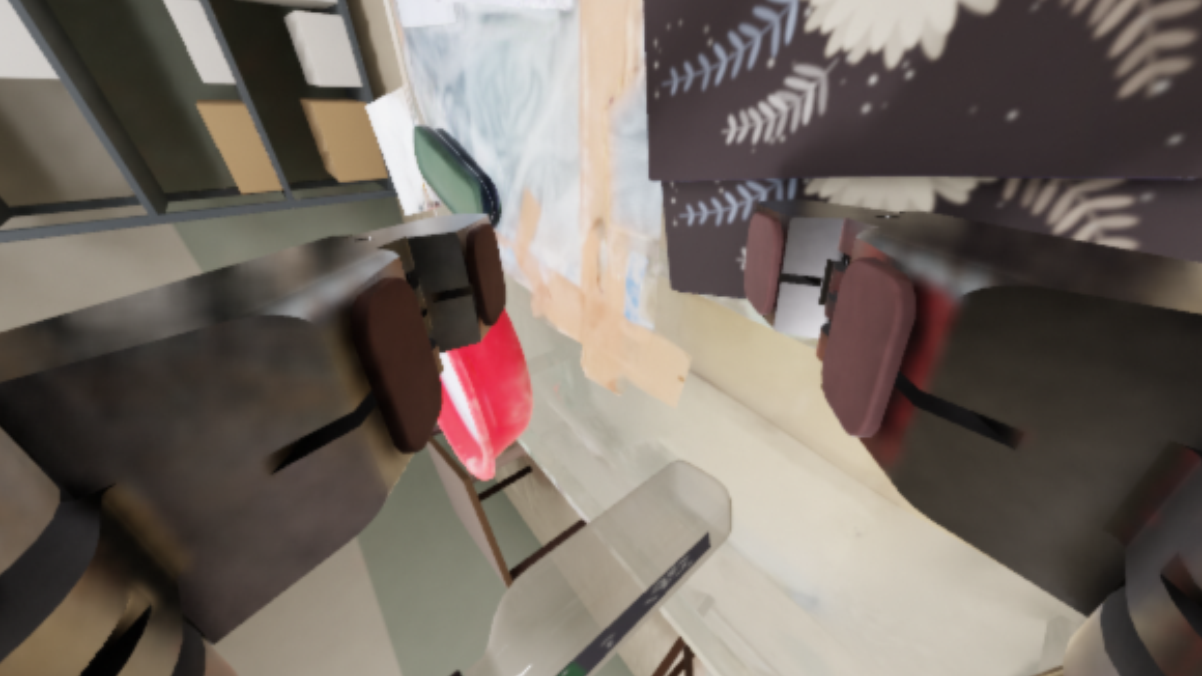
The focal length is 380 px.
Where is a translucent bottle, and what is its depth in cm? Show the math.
Pixel: (666, 550)
Endpoints: (552, 549), (636, 633)
Span in pixels = √((636 - 552)² + (633 - 549)²) = 119 px
Real span ≈ 8.4 cm
Depth = focal length · real span / span in pixels = 380 · 8.4 / 119 = 26.8 cm
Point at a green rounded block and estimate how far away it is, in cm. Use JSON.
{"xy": [444, 173], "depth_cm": 48.3}
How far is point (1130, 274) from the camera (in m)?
0.043
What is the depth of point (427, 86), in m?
0.503
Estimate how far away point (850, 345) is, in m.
0.069
